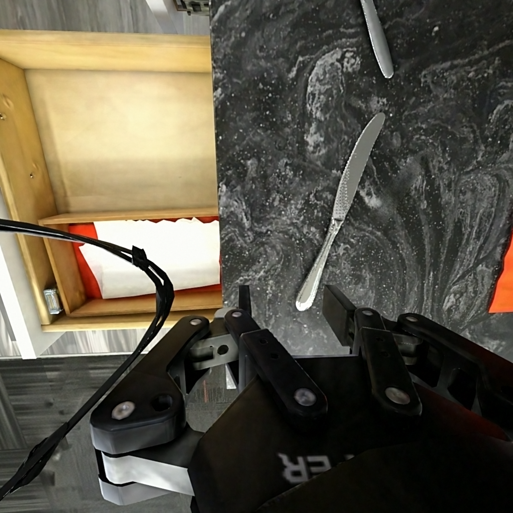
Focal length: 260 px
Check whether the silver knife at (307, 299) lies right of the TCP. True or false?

True

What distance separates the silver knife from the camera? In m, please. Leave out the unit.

0.306

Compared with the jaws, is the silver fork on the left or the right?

right

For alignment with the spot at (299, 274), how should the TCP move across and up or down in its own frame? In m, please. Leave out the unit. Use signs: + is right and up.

[+0.041, -0.032]

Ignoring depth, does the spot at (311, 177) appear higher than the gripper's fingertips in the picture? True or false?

True

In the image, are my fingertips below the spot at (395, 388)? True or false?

False

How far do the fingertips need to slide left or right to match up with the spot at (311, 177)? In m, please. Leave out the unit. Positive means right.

+0.047

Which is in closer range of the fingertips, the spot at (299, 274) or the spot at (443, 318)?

spot at (299, 274)

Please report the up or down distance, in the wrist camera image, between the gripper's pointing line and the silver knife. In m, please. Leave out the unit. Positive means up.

-0.061

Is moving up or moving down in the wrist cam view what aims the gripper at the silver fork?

up

